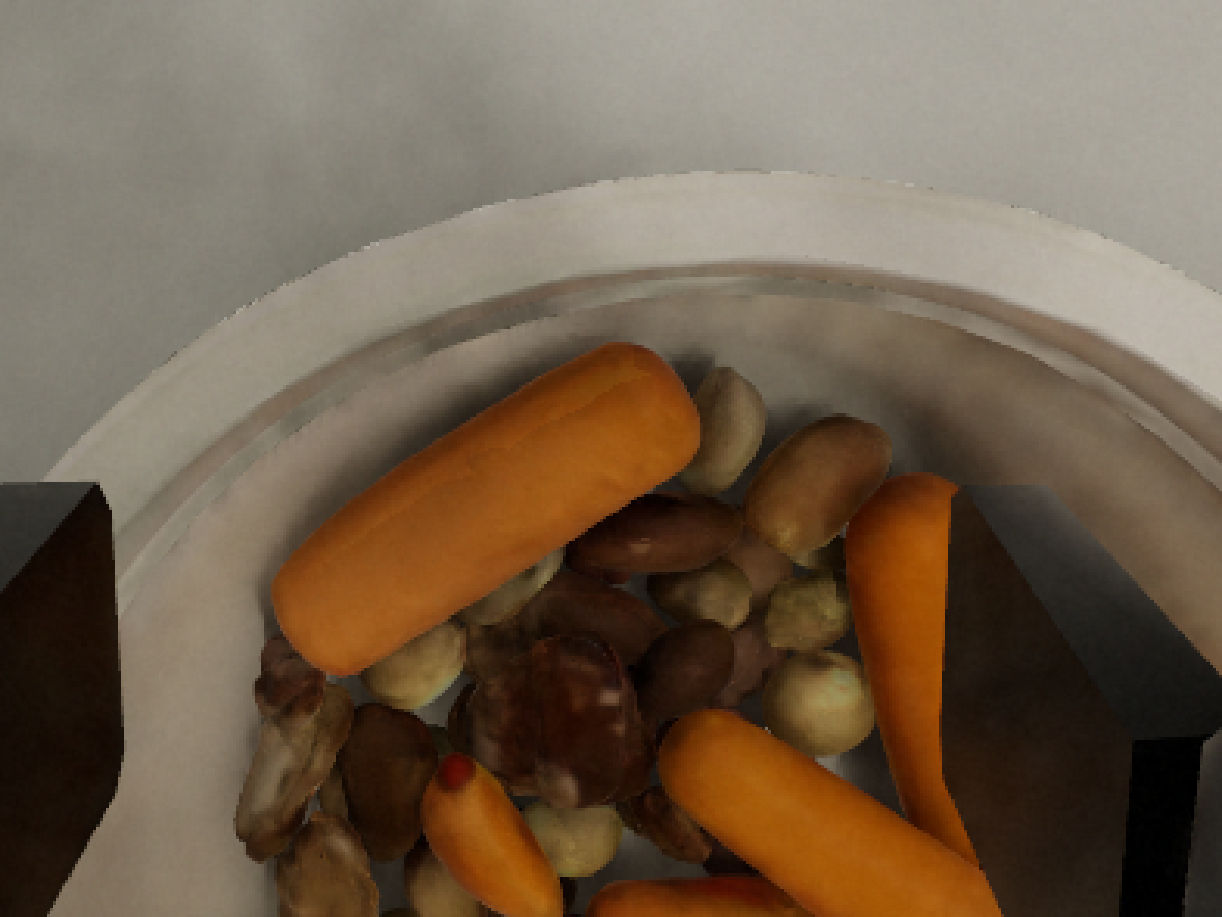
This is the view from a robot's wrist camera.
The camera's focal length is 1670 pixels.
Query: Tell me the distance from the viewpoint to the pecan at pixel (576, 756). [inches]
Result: Approximately 7.4 in.
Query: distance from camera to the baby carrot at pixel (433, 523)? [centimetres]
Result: About 17.6 cm.
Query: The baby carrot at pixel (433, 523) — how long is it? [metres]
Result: Around 0.051 m long.
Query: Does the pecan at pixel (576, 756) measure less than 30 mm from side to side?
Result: Yes.
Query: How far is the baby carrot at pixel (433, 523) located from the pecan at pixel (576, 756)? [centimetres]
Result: Roughly 3.3 cm in a straight line.
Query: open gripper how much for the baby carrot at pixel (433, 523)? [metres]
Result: Around 0.017 m across.
